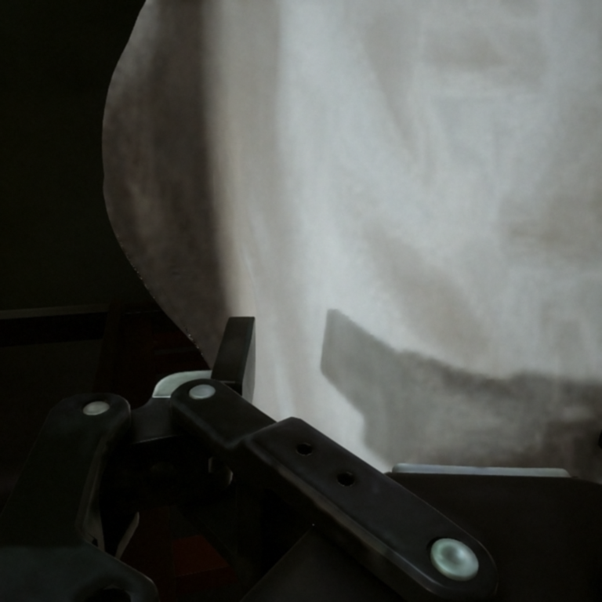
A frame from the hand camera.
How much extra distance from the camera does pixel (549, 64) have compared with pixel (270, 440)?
3.1 centimetres
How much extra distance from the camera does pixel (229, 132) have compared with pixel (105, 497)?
12.5 centimetres
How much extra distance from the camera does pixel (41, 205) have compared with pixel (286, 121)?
77.3 centimetres
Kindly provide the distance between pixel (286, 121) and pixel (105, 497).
12.7 centimetres
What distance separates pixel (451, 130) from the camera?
13.6 centimetres
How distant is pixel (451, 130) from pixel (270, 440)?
8.6 centimetres
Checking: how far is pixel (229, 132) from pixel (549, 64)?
13.8 centimetres
